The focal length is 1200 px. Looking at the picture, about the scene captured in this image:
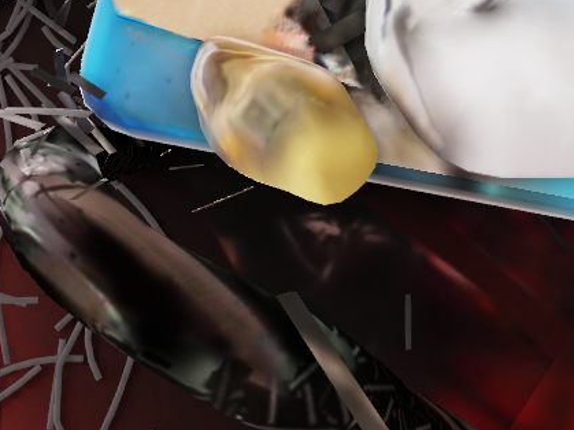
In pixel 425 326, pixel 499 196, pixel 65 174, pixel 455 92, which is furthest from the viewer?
pixel 425 326

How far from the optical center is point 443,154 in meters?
0.791

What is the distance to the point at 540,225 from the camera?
50.20 inches

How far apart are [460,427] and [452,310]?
0.597 ft

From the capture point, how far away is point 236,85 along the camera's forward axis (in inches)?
31.60

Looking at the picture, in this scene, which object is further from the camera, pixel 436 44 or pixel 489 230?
pixel 489 230

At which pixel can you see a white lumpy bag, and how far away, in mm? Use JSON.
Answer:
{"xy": [523, 114], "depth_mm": 733}

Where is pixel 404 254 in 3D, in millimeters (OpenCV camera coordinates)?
(127, 42, 1293)

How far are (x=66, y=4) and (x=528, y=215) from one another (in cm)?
60.4

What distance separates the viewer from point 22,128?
1397 millimetres

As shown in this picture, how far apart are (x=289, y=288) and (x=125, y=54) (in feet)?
1.661

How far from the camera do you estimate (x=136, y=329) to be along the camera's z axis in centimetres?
81.4

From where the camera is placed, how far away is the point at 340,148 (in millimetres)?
770

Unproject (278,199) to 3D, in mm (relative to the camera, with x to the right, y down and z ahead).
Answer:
(-9, -17, 1329)

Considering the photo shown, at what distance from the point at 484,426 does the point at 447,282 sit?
0.155 metres

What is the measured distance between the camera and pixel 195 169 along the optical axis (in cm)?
135.2

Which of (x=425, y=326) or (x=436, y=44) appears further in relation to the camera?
(x=425, y=326)

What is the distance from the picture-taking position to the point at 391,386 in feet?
3.038
